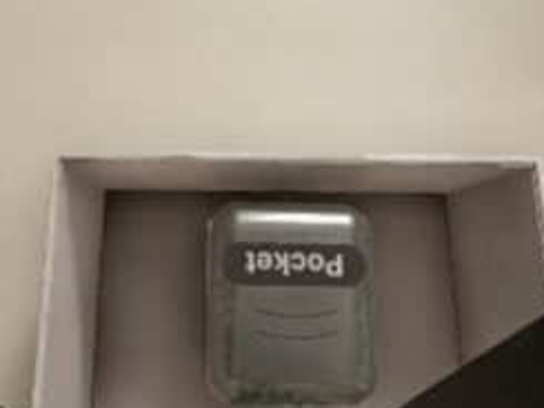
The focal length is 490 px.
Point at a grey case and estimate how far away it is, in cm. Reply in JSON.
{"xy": [258, 315], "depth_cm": 11.1}
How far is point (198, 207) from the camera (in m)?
0.156
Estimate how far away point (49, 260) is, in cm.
10.9
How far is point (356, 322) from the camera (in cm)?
11.0
